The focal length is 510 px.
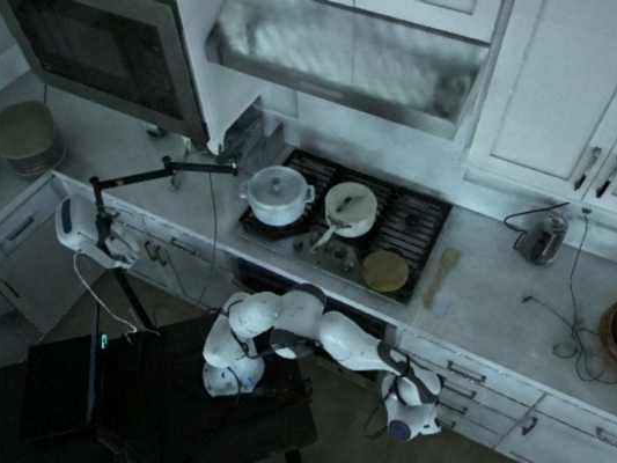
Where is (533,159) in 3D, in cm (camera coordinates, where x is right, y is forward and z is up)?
(65.5, 145.7, 21.1)

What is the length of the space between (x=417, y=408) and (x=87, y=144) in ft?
6.276

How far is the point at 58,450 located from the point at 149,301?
1.251 metres

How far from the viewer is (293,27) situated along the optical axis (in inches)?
55.70

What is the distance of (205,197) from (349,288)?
2.507ft

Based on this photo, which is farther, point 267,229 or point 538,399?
point 267,229

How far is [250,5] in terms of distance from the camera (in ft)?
4.820

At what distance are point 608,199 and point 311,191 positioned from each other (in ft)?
3.422

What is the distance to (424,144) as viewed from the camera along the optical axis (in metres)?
2.006

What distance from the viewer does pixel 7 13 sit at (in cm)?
168.4

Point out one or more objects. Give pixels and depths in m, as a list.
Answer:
- cream pot lid [342,201]: 1.967 m
- cast iron grate [354,174]: 2.224 m

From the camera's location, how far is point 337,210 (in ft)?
6.358

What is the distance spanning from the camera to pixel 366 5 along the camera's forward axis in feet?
4.452

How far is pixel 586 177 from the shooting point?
140.4cm

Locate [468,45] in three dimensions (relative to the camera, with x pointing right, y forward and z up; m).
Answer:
(0.408, 1.285, 0.475)

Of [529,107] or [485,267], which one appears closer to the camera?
[529,107]

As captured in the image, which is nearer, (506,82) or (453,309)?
(506,82)

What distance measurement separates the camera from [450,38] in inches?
51.21
